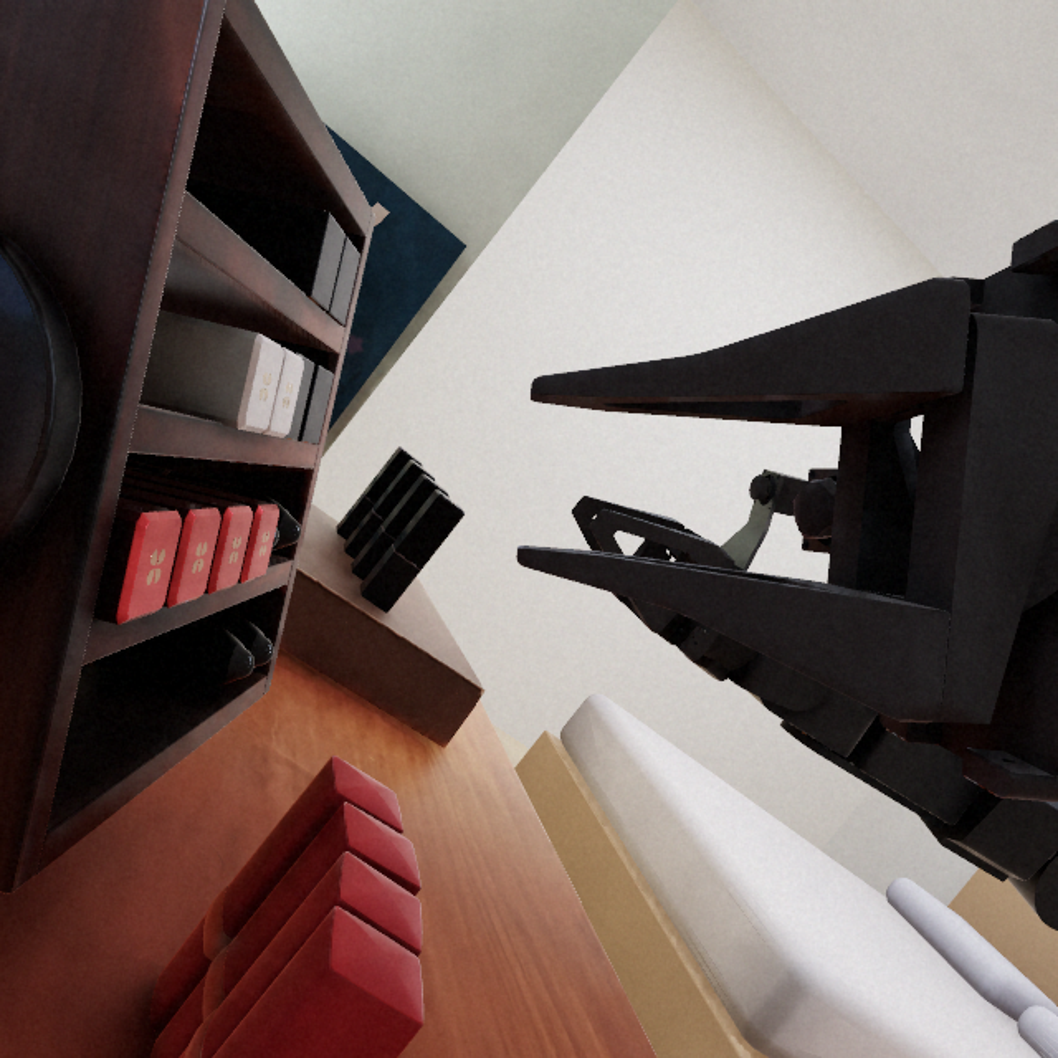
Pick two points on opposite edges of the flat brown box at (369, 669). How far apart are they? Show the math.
True size ≈ 3.3 cm
Edge pixels: (355, 692), (385, 646)
Size in the image = √((385 - 355)² + (692 - 646)²) = 55 px
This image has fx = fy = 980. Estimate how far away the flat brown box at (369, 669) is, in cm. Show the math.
Distance from the camera = focal length × true size / size in the image = 980 × 3.3 / 55 = 58.8 cm
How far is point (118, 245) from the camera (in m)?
0.158
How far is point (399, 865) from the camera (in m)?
0.220
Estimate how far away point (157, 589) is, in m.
0.184
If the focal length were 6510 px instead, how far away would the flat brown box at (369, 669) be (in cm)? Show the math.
Distance from the camera = focal length × true size / size in the image = 6510 × 3.3 / 55 = 390.6 cm
